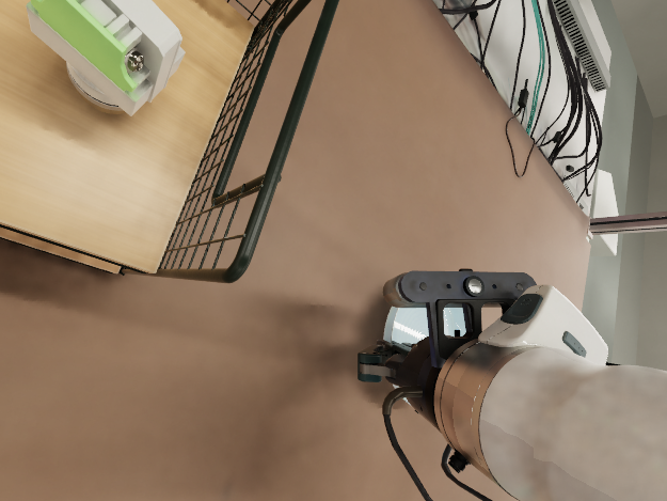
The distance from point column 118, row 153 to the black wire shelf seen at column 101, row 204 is 1.0 in.
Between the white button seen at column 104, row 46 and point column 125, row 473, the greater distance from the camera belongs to point column 125, row 473.
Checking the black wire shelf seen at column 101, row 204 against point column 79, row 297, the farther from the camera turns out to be point column 79, row 297.
